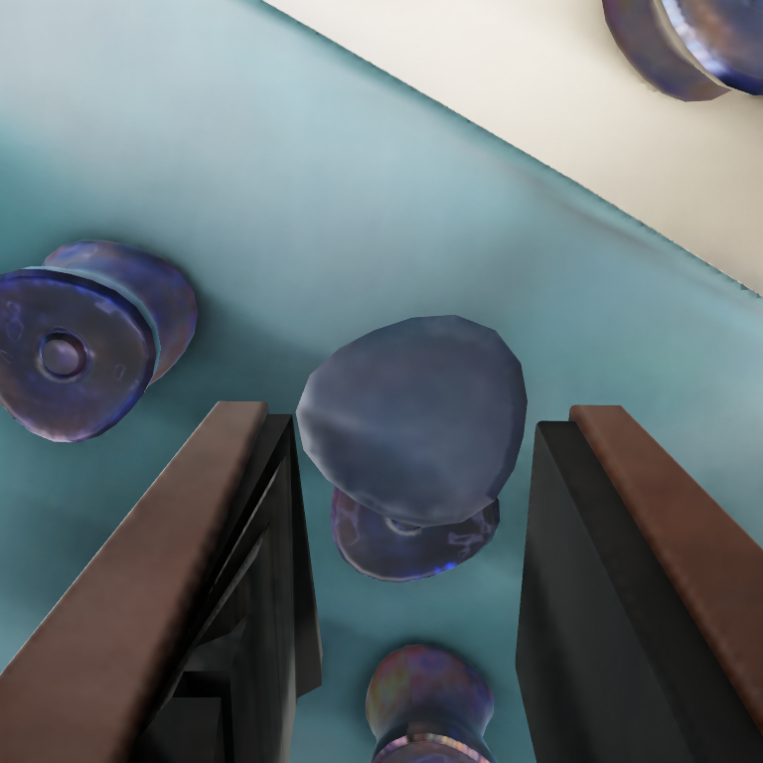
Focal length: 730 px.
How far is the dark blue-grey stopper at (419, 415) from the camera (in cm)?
6.2
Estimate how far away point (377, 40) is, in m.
0.094
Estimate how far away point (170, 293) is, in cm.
10.4
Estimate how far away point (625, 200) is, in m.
0.100
